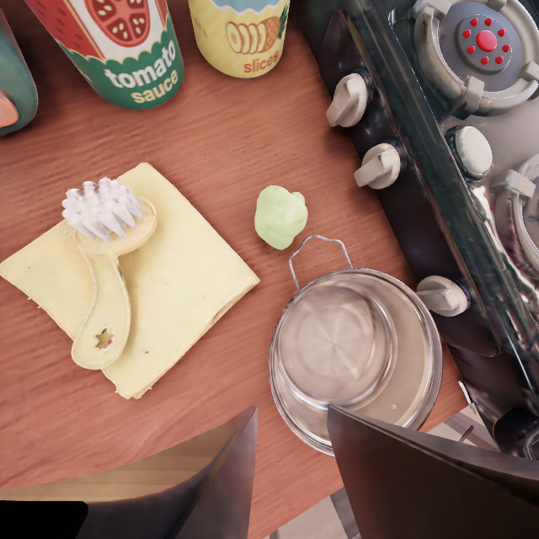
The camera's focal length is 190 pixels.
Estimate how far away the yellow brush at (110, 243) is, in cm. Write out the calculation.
True size ≈ 9.2 cm
Opposite edges: (106, 177), (119, 356)
Apparent size = sqrt((119 - 106)^2 + (356 - 177)^2) = 179 px
Depth = focal length * true size / apparent size = 190 * 9.2 / 179 = 9.8 cm
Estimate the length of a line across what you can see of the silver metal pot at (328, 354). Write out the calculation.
True size ≈ 10.0 cm
Opposite edges: (272, 334), (442, 372)
Apparent size = sqrt((442 - 272)^2 + (372 - 334)^2) = 174 px
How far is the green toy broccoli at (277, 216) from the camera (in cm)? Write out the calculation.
True size ≈ 3.0 cm
Opposite edges: (256, 210), (304, 225)
Apparent size = sqrt((304 - 256)^2 + (225 - 210)^2) = 50 px
Depth = focal length * true size / apparent size = 190 * 3.0 / 50 = 11.4 cm
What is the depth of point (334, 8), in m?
0.12
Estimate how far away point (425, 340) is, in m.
0.11
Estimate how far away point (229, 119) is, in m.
0.14
